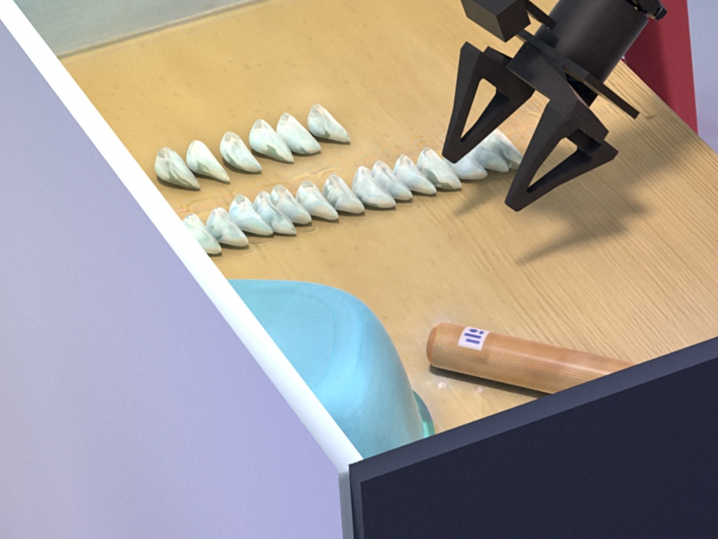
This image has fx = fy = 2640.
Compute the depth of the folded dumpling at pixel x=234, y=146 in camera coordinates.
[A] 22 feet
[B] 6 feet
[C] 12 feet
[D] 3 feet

B

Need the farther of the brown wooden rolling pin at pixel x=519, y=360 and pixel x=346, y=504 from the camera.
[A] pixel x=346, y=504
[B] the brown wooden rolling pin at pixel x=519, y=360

B

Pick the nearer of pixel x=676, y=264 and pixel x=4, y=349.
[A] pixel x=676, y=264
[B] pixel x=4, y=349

B

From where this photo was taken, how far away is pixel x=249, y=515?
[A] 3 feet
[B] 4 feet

A

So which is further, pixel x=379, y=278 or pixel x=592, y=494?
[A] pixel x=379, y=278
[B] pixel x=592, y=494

A

